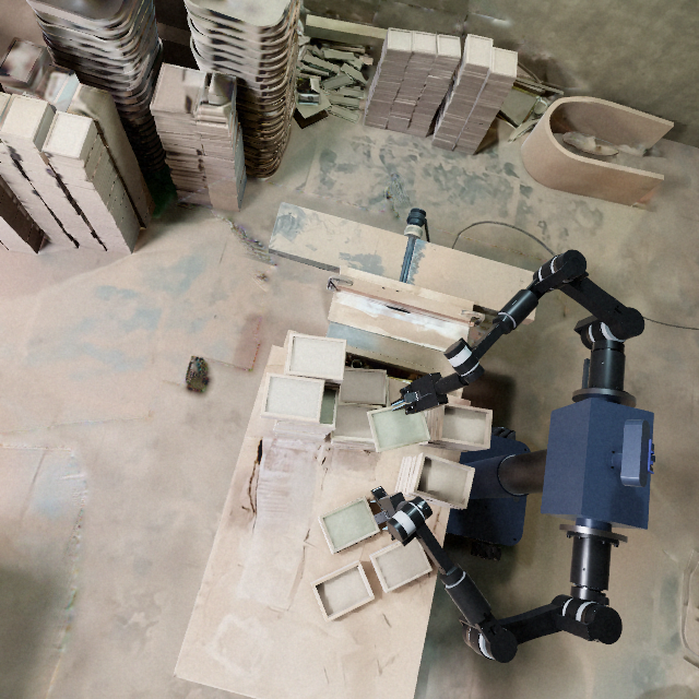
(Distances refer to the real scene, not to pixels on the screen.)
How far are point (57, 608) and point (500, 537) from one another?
1.981m

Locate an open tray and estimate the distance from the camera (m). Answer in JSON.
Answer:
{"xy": [339, 585], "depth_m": 1.954}

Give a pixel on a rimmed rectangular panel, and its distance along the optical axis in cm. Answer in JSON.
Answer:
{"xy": [360, 519], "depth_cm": 198.1}

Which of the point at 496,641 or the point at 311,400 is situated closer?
the point at 496,641

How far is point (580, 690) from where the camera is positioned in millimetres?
2706

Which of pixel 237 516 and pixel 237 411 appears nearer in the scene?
pixel 237 516

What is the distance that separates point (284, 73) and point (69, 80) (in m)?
0.874

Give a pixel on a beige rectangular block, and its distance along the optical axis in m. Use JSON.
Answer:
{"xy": [223, 190], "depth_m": 2.928}

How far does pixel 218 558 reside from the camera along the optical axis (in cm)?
193.3

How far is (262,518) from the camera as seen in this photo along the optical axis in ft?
6.513

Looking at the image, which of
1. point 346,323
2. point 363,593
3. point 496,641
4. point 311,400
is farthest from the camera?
point 346,323

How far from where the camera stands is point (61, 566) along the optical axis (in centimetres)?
255.3

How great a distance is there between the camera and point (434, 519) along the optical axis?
2.062m

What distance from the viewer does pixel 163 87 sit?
2422mm

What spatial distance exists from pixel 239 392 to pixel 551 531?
171.3cm

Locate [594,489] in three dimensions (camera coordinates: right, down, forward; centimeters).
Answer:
(62.0, 35.5, 145.1)

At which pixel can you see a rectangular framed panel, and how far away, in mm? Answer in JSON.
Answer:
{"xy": [405, 568], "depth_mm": 1959}

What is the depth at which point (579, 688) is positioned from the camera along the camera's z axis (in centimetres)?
270.8

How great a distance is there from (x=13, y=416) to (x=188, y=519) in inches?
37.51

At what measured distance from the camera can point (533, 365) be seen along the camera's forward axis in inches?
122.64

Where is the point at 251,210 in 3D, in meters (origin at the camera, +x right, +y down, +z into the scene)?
(-0.534, -0.760, 3.133)
